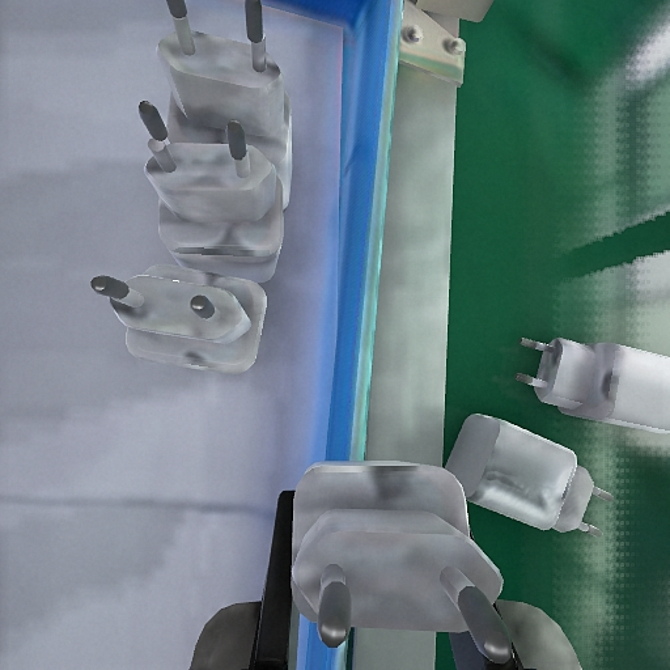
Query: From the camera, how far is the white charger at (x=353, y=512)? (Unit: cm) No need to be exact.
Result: Roughly 7 centimeters
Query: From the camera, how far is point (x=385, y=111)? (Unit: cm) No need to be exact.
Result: Roughly 15 centimeters
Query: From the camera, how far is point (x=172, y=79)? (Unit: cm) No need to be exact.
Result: Roughly 9 centimeters
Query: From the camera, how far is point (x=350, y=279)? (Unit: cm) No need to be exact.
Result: Roughly 15 centimeters
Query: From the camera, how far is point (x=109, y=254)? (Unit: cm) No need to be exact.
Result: Roughly 14 centimeters
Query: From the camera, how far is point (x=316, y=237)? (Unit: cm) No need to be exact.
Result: Roughly 16 centimeters
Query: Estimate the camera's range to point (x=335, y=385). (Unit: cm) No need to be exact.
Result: Roughly 15 centimeters
